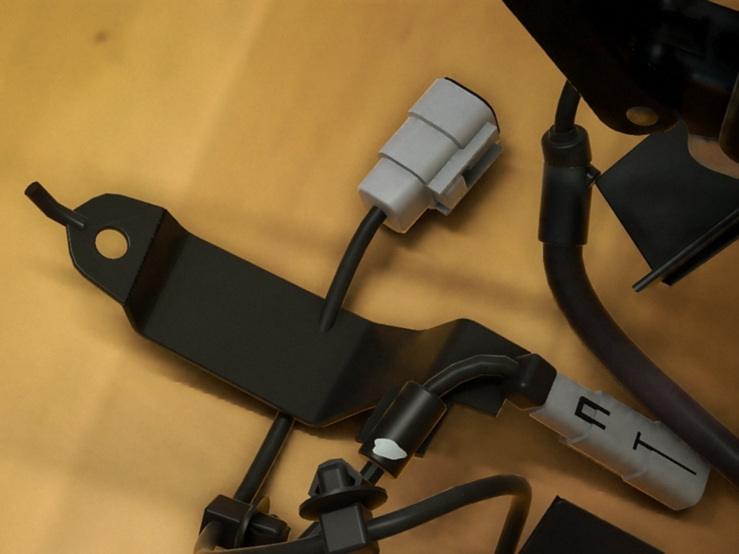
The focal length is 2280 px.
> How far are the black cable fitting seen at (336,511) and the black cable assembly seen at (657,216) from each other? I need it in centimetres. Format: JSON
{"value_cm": 8.9}
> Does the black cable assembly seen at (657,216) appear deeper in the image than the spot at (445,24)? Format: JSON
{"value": false}
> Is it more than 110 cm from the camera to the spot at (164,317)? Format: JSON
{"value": false}
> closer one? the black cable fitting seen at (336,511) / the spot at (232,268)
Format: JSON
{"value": "black cable fitting seen at (336,511)"}
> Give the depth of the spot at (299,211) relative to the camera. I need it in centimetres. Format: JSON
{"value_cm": 49.6}
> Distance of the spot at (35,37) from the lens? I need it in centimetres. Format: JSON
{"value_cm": 51.8}
